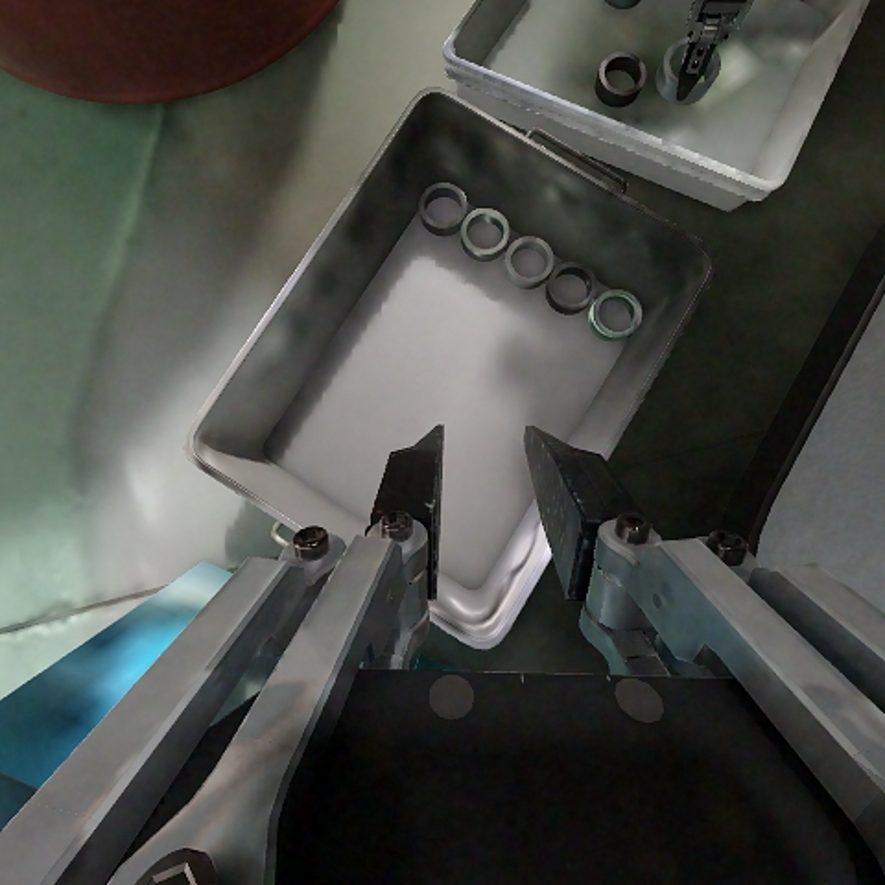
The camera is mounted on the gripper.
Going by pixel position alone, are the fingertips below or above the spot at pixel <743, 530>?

above

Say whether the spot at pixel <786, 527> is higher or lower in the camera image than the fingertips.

lower

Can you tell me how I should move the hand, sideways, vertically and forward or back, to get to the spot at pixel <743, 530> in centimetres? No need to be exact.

right by 24 cm / down by 16 cm / forward by 16 cm

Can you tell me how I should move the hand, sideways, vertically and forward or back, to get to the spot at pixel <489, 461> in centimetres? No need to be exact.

right by 3 cm / down by 15 cm / forward by 26 cm

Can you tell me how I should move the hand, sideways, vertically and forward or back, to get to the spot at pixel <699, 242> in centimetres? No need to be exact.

right by 20 cm / up by 6 cm / forward by 26 cm

